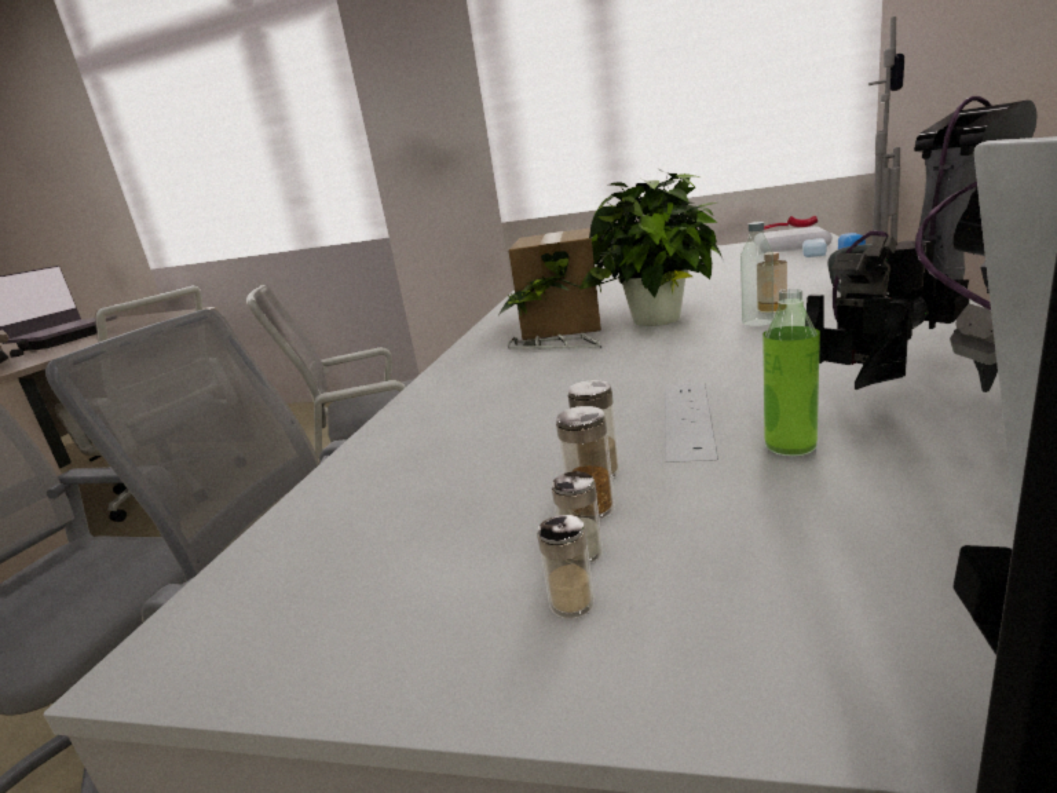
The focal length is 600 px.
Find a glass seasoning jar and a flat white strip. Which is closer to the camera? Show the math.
Glass seasoning jar: at (560, 580), depth ≈ 53.7 cm
Flat white strip: at (684, 431), depth ≈ 88.7 cm
Comparison: 53.7 < 88.7
Answer: glass seasoning jar
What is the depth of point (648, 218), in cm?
133.8
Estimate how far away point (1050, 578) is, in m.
0.18
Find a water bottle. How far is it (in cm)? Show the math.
Location: (752, 310)
Edge pixels: (756, 231), (756, 326)
Span in pixels = 326 − 231 = 95 px
Real span ≈ 20.4 cm
Distance = focal length × real span / span in pixels = 600 × 20.4 / 95 = 128.8 cm
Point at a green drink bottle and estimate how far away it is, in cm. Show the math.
Location: (800, 336)
Edge pixels: (791, 289), (791, 455)
Span in pixels = 455 − 289 = 166 px
Real span ≈ 21.1 cm
Distance = focal length × real span / span in pixels = 600 × 21.1 / 166 = 76.3 cm
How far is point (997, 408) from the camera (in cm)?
81.4
